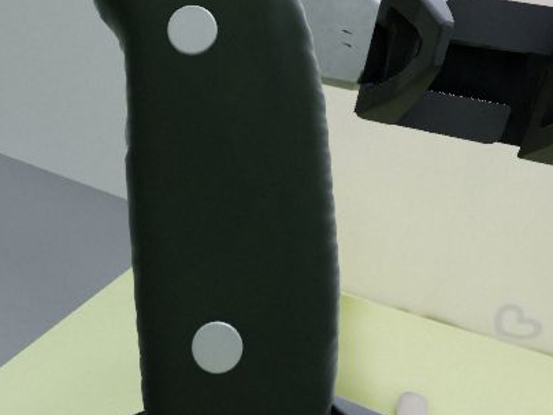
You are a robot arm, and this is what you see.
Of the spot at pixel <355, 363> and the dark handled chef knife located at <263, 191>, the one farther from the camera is the spot at pixel <355, 363>.
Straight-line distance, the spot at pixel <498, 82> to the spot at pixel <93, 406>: 38.4 cm.
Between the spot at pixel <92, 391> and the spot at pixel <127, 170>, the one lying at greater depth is the spot at pixel <92, 391>.
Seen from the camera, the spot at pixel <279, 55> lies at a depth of 5.5 cm.
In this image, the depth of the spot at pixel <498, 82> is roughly 20.1 cm.
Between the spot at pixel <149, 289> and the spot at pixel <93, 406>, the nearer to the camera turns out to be the spot at pixel <149, 289>.
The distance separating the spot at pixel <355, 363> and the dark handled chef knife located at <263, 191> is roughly 44.0 cm.
